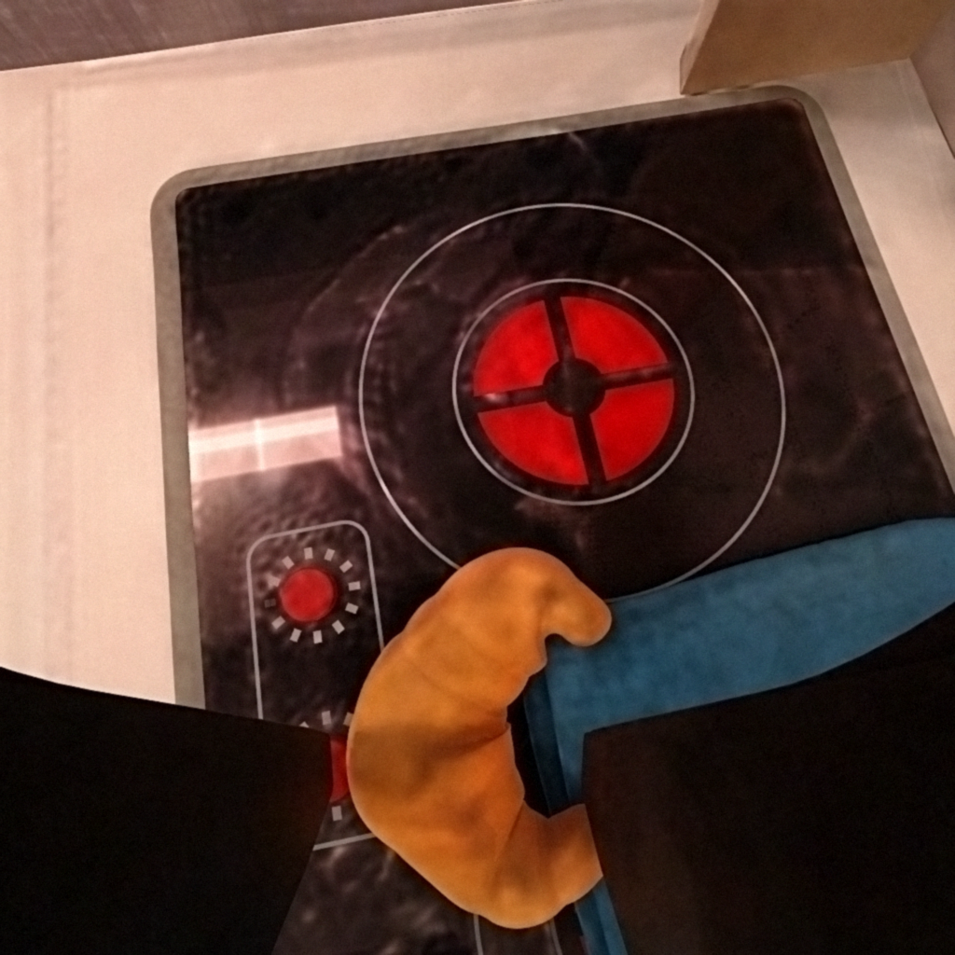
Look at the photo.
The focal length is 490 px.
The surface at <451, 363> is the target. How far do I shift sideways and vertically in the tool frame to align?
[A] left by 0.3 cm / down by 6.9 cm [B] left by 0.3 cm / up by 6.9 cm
B

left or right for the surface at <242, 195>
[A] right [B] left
B

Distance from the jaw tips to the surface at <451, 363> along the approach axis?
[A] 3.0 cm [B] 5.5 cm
B

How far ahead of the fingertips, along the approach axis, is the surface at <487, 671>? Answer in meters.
0.006 m

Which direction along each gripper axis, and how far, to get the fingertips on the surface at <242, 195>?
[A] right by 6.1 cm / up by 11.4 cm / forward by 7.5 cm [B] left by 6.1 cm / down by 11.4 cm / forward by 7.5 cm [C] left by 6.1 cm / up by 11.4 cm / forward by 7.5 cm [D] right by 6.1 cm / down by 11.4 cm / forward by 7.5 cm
C

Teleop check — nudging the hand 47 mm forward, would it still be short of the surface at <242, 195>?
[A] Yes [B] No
A

